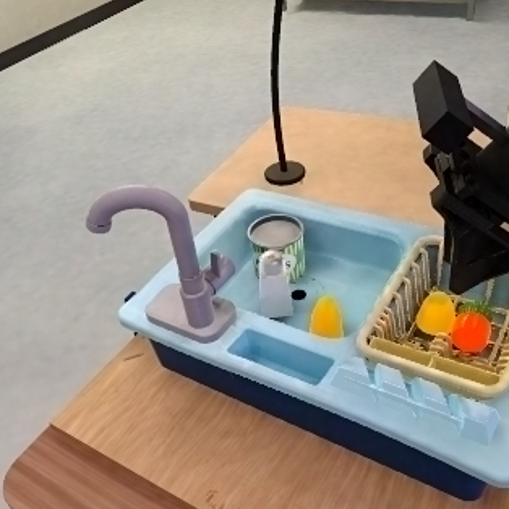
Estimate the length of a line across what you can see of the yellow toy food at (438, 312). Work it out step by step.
Actual span ≈ 4.3 cm
Endpoints: (428, 333), (448, 295)
Apparent span = sqrt((448 - 428)^2 + (333 - 295)^2) = 43 px
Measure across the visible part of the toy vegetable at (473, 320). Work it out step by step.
Actual span ≈ 5.0 cm
Endpoints: (465, 351), (478, 301)
Apparent span = sqrt((478 - 465)^2 + (351 - 301)^2) = 52 px
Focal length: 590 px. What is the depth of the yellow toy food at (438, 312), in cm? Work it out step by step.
Depth = focal length * actual span / apparent span = 590 * 4.3 / 43 = 59.0 cm
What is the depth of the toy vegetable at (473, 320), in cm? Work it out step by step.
Depth = focal length * actual span / apparent span = 590 * 5.0 / 52 = 56.7 cm
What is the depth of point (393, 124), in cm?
111.6
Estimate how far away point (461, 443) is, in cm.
44.2
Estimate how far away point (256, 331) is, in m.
0.562
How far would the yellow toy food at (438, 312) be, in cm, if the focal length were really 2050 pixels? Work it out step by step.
Depth = focal length * actual span / apparent span = 2050 * 4.3 / 43 = 205.0 cm
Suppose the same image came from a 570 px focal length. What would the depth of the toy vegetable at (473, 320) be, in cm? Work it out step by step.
Depth = focal length * actual span / apparent span = 570 * 5.0 / 52 = 54.8 cm
